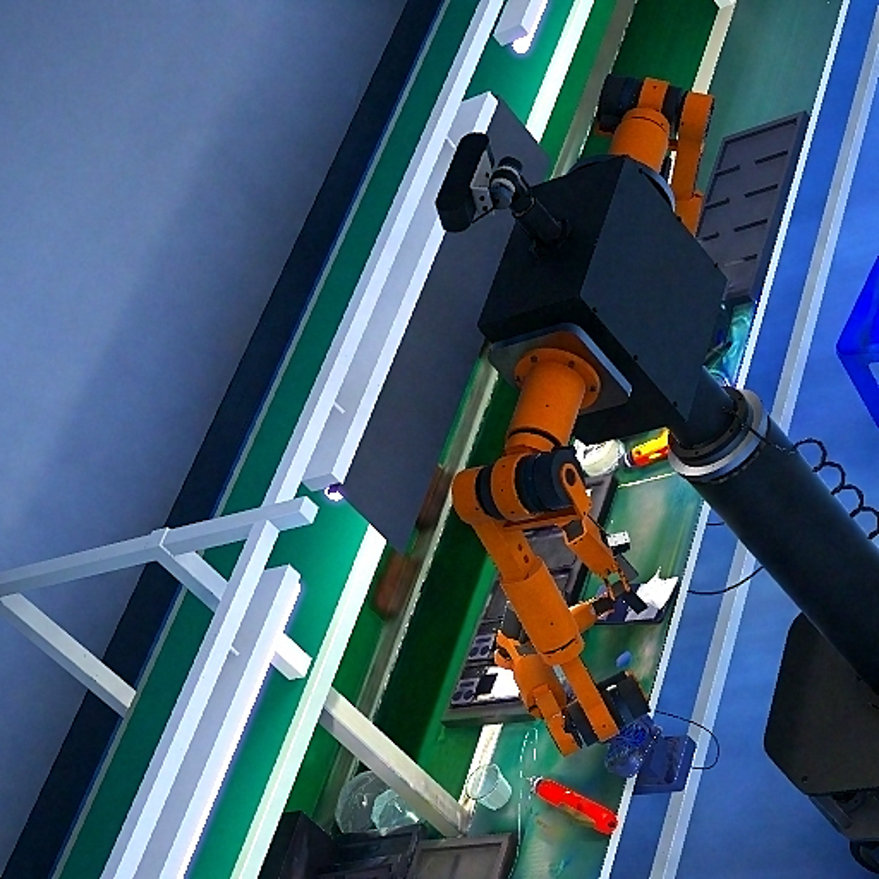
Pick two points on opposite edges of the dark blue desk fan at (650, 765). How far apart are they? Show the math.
True size ≈ 9.8 cm
Endpoints: (638, 794), (664, 736)
Size in the image = √((664 - 638)² + (794 - 736)²) = 64 px
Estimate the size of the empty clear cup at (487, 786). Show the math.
True size ≈ 7.2 cm
Endpoints: (473, 772), (504, 803)
Size in the image = √((504 - 473)² + (803 - 772)²) = 44 px
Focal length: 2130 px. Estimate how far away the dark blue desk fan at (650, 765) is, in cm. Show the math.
Distance = focal length · true size / size in the image = 2130 · 9.8 / 64 = 326.2 cm
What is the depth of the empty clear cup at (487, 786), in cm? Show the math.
Distance = focal length · true size / size in the image = 2130 · 7.2 / 44 = 348.5 cm
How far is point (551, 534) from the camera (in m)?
3.736
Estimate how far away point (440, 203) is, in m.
2.862
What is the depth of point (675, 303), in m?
2.990
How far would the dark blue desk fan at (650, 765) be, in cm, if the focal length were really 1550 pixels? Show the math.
Distance = focal length · true size / size in the image = 1550 · 9.8 / 64 = 237.3 cm
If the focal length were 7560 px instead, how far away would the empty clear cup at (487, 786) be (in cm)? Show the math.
Distance = focal length · true size / size in the image = 7560 · 7.2 / 44 = 1237.1 cm
